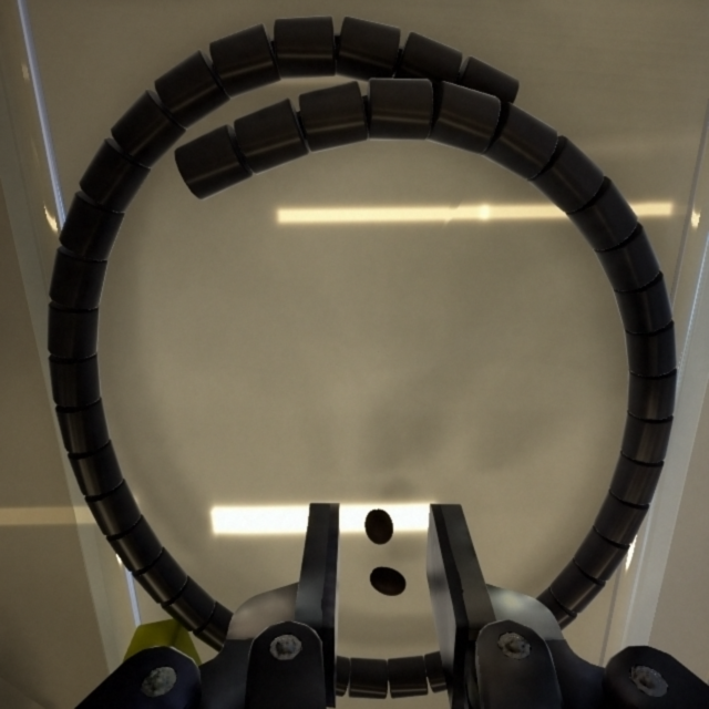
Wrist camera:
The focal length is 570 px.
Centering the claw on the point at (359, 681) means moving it one centimetre left and six centimetres down.
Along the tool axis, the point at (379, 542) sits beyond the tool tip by one centimetre.
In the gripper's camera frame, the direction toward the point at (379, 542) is down.
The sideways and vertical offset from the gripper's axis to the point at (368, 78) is zero centimetres left and ten centimetres up.
